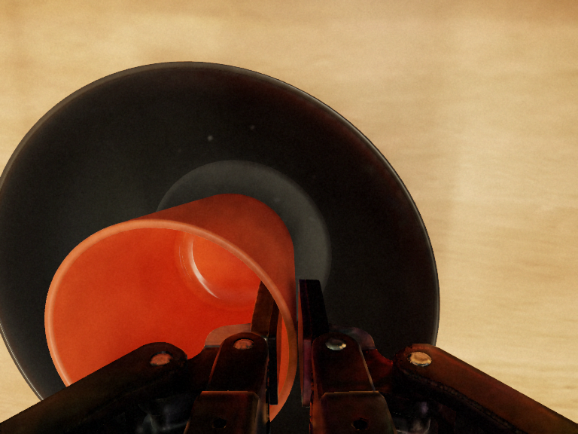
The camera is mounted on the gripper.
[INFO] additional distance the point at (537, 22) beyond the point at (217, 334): 2.5 inches.
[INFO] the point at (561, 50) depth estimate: 7.1 inches.
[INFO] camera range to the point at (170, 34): 7.8 inches.
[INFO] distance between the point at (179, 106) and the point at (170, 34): 1.8 inches.
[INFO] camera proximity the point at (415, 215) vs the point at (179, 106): The point at (415, 215).
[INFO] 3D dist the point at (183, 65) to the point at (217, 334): 3.3 inches.
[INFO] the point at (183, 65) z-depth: 5.4 inches.
